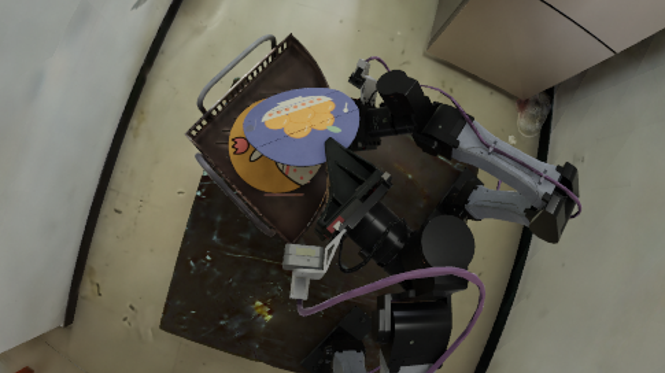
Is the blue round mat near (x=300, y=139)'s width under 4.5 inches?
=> no
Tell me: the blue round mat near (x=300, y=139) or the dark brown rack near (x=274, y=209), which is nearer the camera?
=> blue round mat
